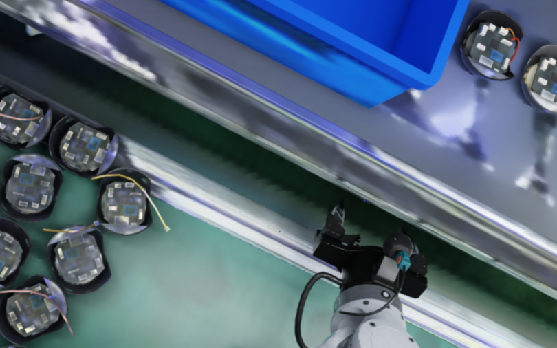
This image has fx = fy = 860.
The depth at the housing at <142, 177> is 104.4 cm.
The Euclidean distance from the spot at pixel <128, 263> to the housing at <142, 177> measures 10.5 cm.
The camera sees the spot at pixel <513, 224> at a depth of 92.3 cm.
The distance separating the spot at pixel <154, 95> and the spot at pixel <172, 340> is roughly 30.9 cm.
The estimated depth of the spot at pixel <306, 67> from the camera is 88.9 cm.
The distance from the camera to the spot at pixel <128, 263> is 104.3 cm.
The picture puts the spot at pixel <417, 257> at a depth of 103.4 cm.
